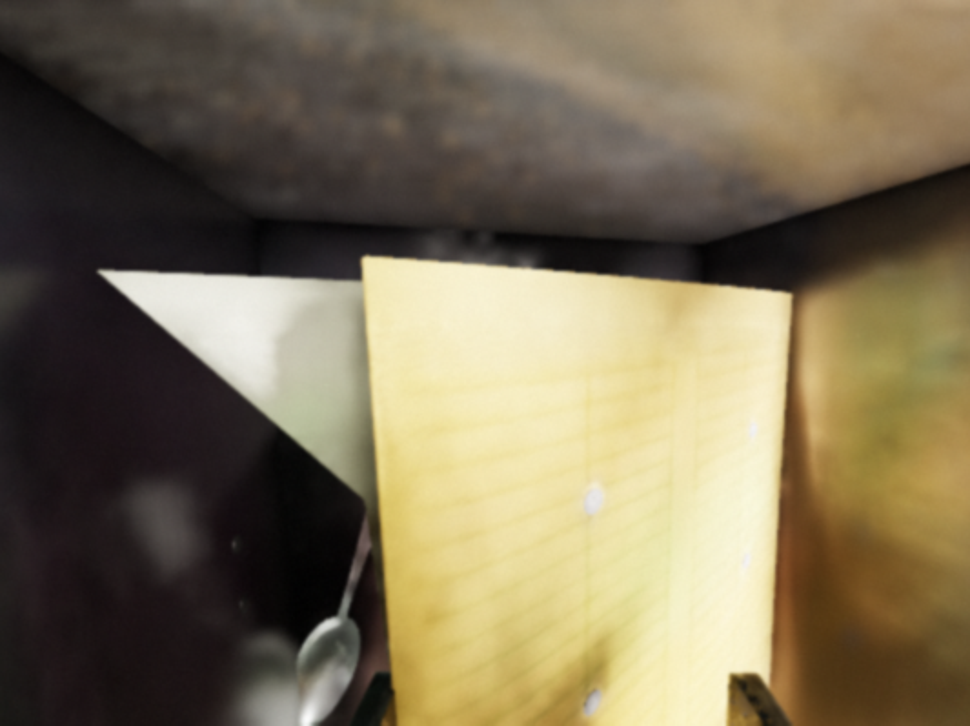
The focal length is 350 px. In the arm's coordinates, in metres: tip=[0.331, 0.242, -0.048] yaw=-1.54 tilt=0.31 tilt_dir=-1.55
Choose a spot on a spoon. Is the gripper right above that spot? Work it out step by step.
Spoon: at (339, 650)
Where the gripper would land: (553, 637)
Error right in the picture: about -0.093 m
Error up in the picture: about -0.103 m
Picture right, in the arm's axes = (cos(yaw), sin(yaw)) = (cos(-1.54), sin(-1.54)) = (0.031, -1.000)
Picture up, in the arm's axes = (-sin(yaw), cos(yaw)) = (1.000, 0.031)
Move = error right * picture right + error up * picture up = -0.093 * (0.031, -1.000) + (-0.103) * (1.000, 0.031) = (-0.106, 0.090) m
Goal = tip + move = (0.331, 0.242) + (-0.106, 0.090) = (0.225, 0.332) m
Distance to move = sqrt((-0.106)^2 + 0.090^2) = 0.139 m
Lined up (within 0.02 m)? 0.139 >= 0.02, so no
